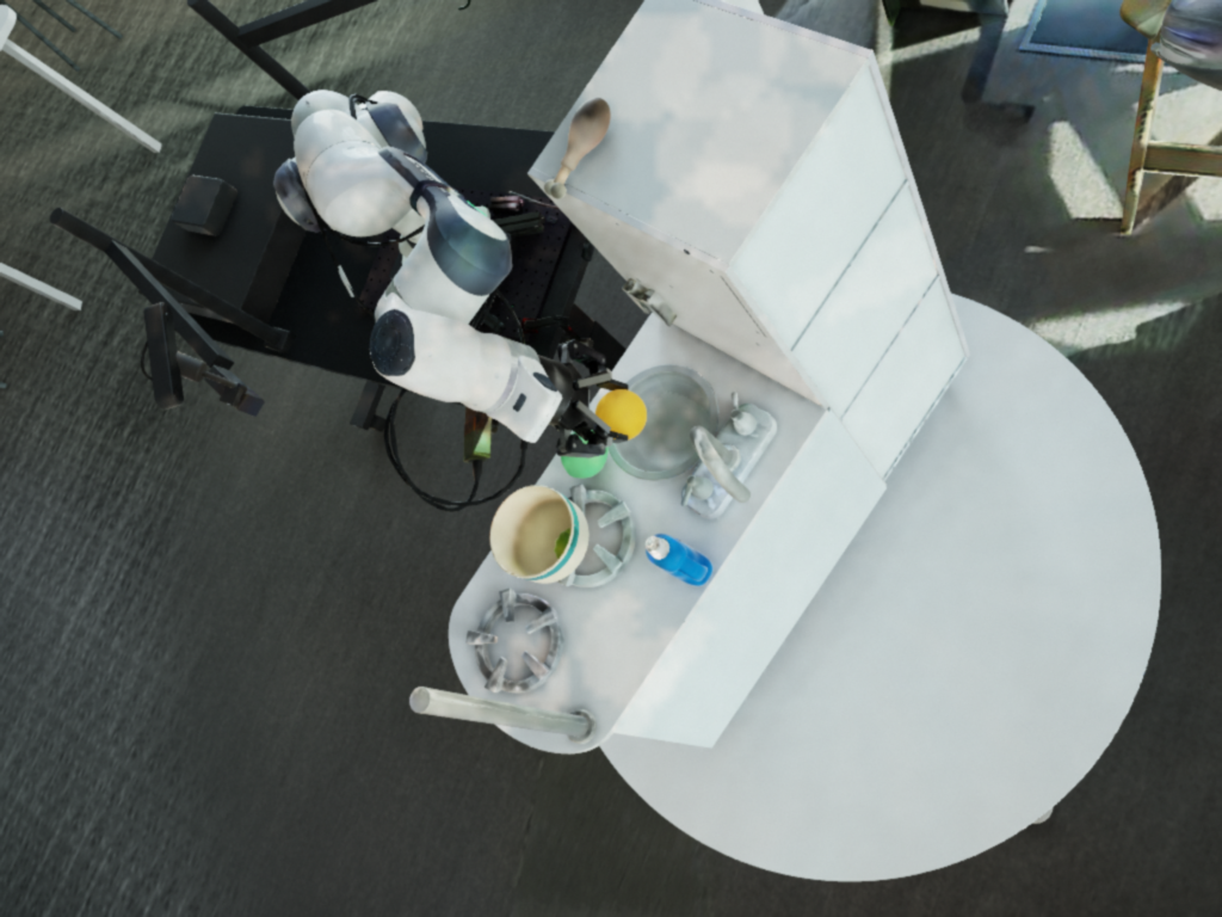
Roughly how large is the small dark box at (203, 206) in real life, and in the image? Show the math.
Real size: about 13.6 cm
Opposite edges: (193, 231), (216, 177)
Apparent size = sqrt((216 - 193)^2 + (231 - 177)^2) = 59 px
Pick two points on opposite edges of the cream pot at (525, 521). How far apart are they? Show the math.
Real size: about 13.3 cm
Opposite edges: (495, 513), (583, 557)
Apparent size = sqrt((583 - 495)^2 + (557 - 513)^2) = 98 px
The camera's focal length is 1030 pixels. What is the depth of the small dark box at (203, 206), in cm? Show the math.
Distance = focal length * real size / apparent size = 1030 * 13.6 / 59 = 237.4 cm
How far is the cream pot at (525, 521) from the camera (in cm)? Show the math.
Distance = focal length * real size / apparent size = 1030 * 13.3 / 98 = 139.8 cm
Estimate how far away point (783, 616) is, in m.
1.566
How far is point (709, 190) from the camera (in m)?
1.014
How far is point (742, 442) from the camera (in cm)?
131.5
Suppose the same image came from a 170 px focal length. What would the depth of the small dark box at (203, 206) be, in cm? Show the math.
Distance = focal length * real size / apparent size = 170 * 13.6 / 59 = 39.2 cm
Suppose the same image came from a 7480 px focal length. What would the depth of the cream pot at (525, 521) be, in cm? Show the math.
Distance = focal length * real size / apparent size = 7480 * 13.3 / 98 = 1015.1 cm
